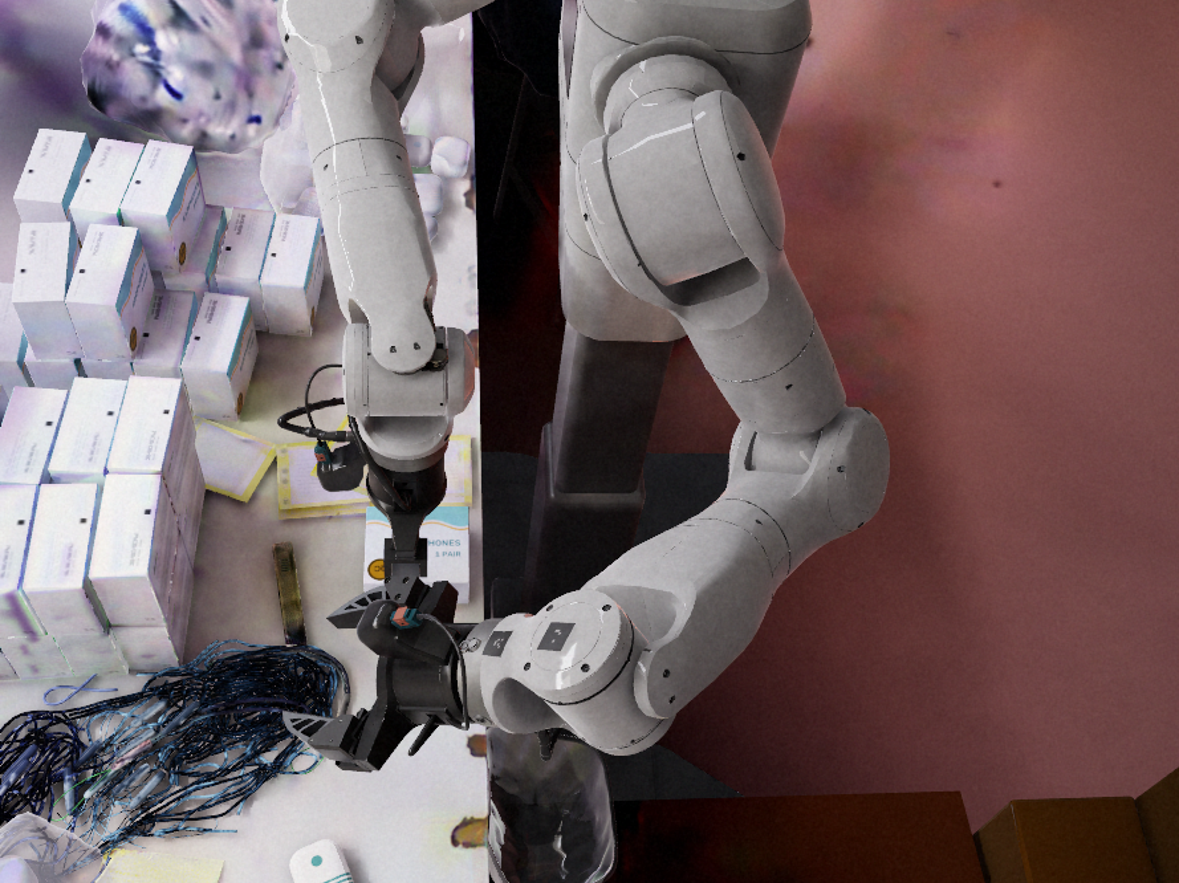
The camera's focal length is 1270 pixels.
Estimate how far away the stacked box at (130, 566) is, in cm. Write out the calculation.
True span ≈ 13.2 cm
Endpoints: (123, 623), (143, 474)
Span in pixels = √((143 - 123)² + (623 - 474)²) = 150 px
Depth = focal length · true span / span in pixels = 1270 · 13.2 / 150 = 111.8 cm
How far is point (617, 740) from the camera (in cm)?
83.4
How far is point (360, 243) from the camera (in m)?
1.027
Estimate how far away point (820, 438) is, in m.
1.018
